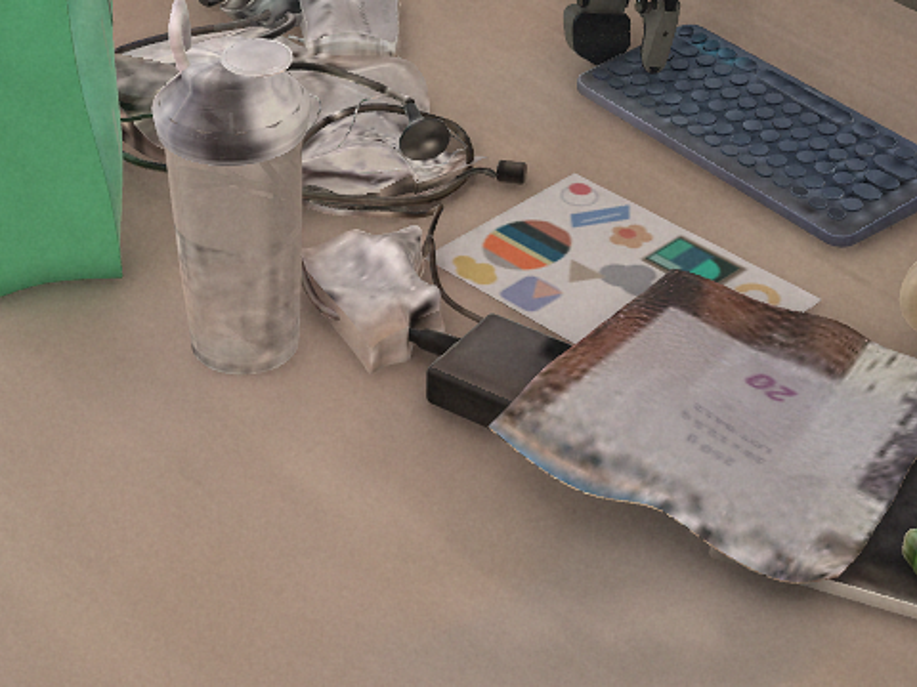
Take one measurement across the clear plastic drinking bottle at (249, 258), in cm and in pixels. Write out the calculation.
Real size ≈ 7.6 cm
Edge pixels: (179, 261), (301, 256)
Apparent size = √((301 − 179)² + (261 − 256)²) = 122 px
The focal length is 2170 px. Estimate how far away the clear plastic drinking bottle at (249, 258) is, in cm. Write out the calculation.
Distance from the camera = focal length × real size ÷ apparent size = 2170 × 7.6 ÷ 122 = 135.2 cm
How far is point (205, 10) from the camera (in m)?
1.780
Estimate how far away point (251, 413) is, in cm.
136.1
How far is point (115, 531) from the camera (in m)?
1.273
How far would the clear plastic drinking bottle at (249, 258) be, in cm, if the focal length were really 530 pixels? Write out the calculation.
Distance from the camera = focal length × real size ÷ apparent size = 530 × 7.6 ÷ 122 = 33.0 cm
